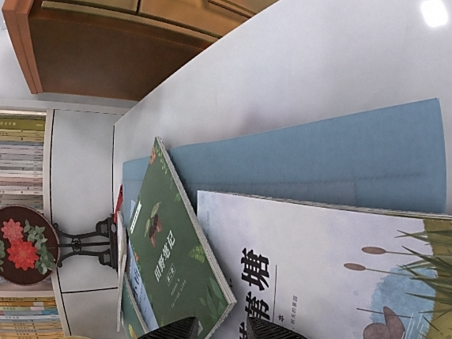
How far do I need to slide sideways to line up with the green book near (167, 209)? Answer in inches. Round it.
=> left 2
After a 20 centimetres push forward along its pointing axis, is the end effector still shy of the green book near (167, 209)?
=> Nope
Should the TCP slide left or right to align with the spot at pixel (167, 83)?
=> left
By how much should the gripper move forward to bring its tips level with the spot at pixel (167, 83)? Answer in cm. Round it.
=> 17
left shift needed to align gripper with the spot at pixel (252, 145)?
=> Nope
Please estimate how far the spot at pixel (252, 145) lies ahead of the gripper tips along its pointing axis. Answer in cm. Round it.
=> 2
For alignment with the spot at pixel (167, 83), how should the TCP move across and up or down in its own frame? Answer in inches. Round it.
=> left 3, up 9
